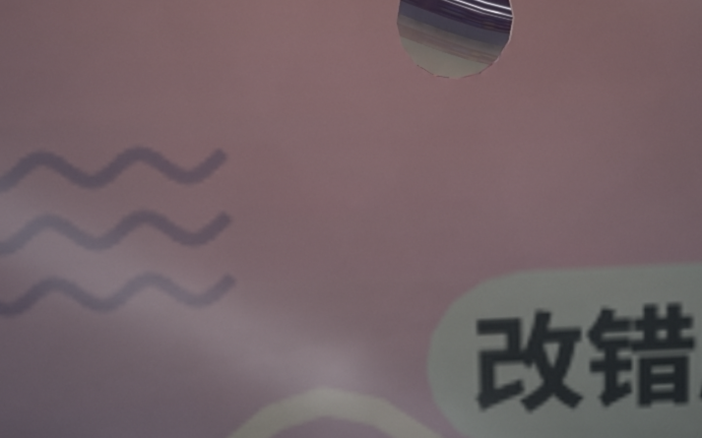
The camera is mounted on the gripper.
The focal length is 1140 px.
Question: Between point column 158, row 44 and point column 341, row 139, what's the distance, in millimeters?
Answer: 13 mm

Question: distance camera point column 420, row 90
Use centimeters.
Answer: 7.0 cm

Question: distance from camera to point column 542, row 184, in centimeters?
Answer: 7.1 cm

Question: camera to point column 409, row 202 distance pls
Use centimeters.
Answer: 7.1 cm

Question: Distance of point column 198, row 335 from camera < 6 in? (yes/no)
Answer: yes

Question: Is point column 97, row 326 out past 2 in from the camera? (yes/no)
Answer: yes

